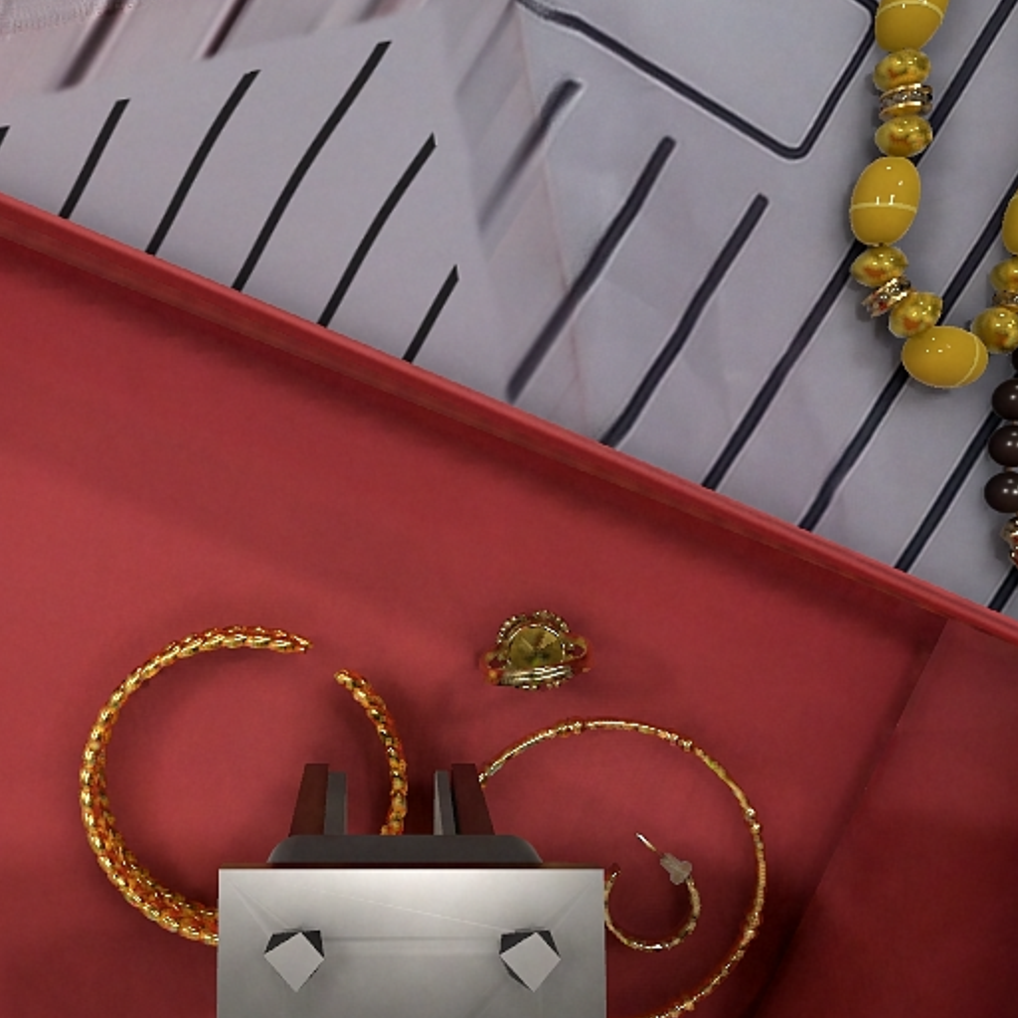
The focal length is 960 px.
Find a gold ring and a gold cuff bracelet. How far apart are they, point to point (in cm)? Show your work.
Gold ring: pixel (527, 647), depth ≈ 17.1 cm
Gold cuff bracelet: pixel (160, 903), depth ≈ 17.7 cm
Offset in the image plane ≈ 8.2 cm
Depth offset = 17.7 − 17.1 = 0.6 cm
Distance = √(offset in the image plane² + depth offset²) = √(8.2² + 0.6²) = 8.2 cm
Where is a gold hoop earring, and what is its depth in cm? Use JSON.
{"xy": [647, 945], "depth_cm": 17.7}
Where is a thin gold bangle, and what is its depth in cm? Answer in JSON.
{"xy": [750, 822], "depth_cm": 17.6}
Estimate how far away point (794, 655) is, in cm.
17.5
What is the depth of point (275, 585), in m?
0.176
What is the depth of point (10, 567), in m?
0.176
